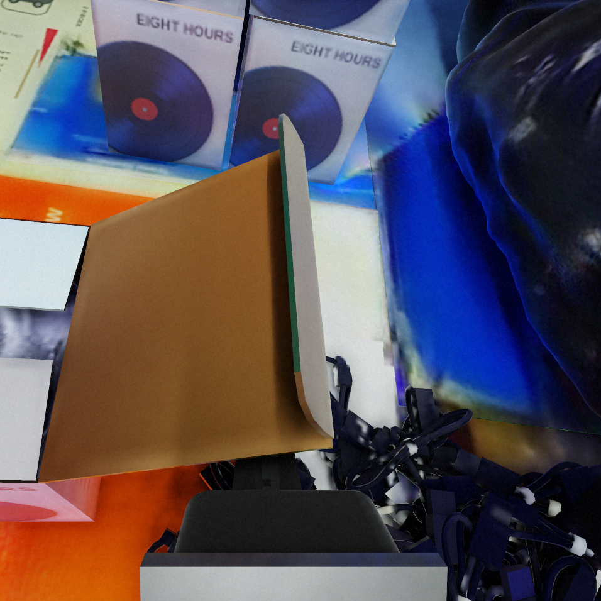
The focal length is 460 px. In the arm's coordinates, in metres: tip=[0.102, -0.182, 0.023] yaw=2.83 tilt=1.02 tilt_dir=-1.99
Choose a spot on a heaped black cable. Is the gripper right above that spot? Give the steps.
Heaped black cable: at (374, 485)
Spot straight below the gripper: (224, 484)
Offset right in the image ≈ 0.077 m
Offset up in the image ≈ 0.002 m
Image right, in the arm's axes = (cos(yaw), sin(yaw)) = (cos(2.83), sin(2.83)) = (-0.952, 0.307)
Image up, in the arm's axes = (-sin(yaw), cos(yaw)) = (-0.307, -0.952)
Move = offset right × image right + offset up × image up = 0.077 × (-0.952, 0.307) + 0.002 × (-0.307, -0.952) = (-0.074, 0.022) m
Target = tip + move = (0.102, -0.182) + (-0.074, 0.022) = (0.028, -0.160) m
Length of the move = √((-0.074)² + 0.022²) = 0.077 m
Lined up (within 0.02 m)? 0.077 ≥ 0.02, so no
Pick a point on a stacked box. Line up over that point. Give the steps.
Stacked box: at (155, 103)
Spot straight below the gripper: (224, 484)
Offset right in the image ≈ -0.058 m
Offset up in the image ≈ 0.250 m
Image right, in the arm's axes = (cos(yaw), sin(yaw)) = (cos(2.83), sin(2.83)) = (-0.952, 0.307)
Image up, in the arm's axes = (-sin(yaw), cos(yaw)) = (-0.307, -0.952)
Move = offset right × image right + offset up × image up = -0.058 × (-0.952, 0.307) + 0.250 × (-0.307, -0.952) = (-0.022, -0.256) m
Target = tip + move = (0.102, -0.182) + (-0.022, -0.256) = (0.080, -0.438) m
Length of the move = √((-0.022)² + (-0.256)²) = 0.257 m
Lined up before the move (within 0.02 m)? 0.257 ≥ 0.02, so no
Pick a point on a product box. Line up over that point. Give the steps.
Product box: at (234, 314)
Spot straight below the gripper: (224, 484)
Offset right in the image ≈ -0.012 m (measured parallel to the ground, though from here the point appears right of the landing spot)
Offset up in the image ≈ 0.025 m
Image right, in the arm's axes = (cos(yaw), sin(yaw)) = (cos(2.83), sin(2.83)) = (-0.952, 0.307)
Image up, in the arm's axes = (-sin(yaw), cos(yaw)) = (-0.307, -0.952)
Move = offset right × image right + offset up × image up = -0.012 × (-0.952, 0.307) + 0.025 × (-0.307, -0.952) = (0.004, -0.027) m
Target = tip + move = (0.102, -0.182) + (0.004, -0.027) = (0.106, -0.209) m
Length of the move = √(0.004² + (-0.027)²) = 0.027 m
Lined up before the move (within 0.02 m)? 0.027 ≥ 0.02, so no
